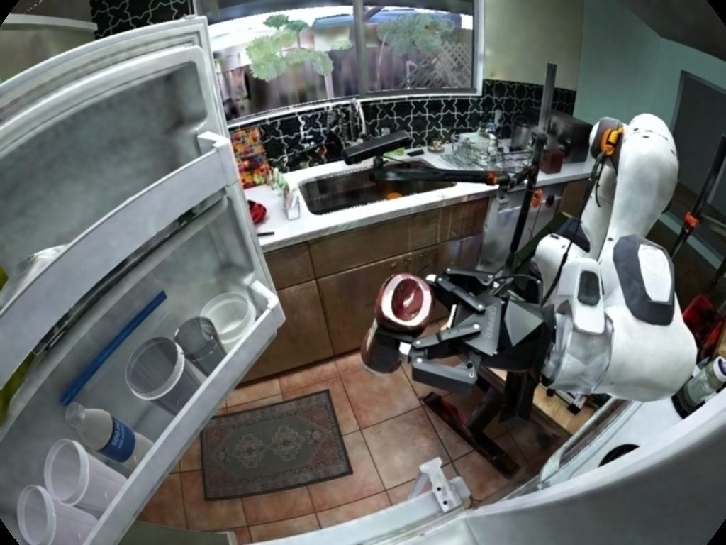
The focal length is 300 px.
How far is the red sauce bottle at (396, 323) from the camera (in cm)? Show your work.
Actual size: about 4.9 cm
Edges: (375, 316), (423, 332)
Apparent size = sqrt((423 - 375)^2 + (332 - 316)^2) = 51 px
Distance from the camera = focal length * actual size / apparent size = 300 * 4.9 / 51 = 28.8 cm
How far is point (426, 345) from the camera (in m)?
0.262
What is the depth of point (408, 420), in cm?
142.9
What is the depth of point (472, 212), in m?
1.376
